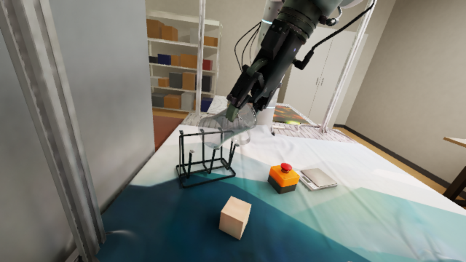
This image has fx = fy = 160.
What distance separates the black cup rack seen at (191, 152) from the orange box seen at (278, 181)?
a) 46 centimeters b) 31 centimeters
b) 31 centimeters
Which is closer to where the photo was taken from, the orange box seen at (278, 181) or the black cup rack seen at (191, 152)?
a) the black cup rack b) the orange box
a) the black cup rack
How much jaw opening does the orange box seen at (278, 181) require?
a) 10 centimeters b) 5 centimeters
a) 10 centimeters
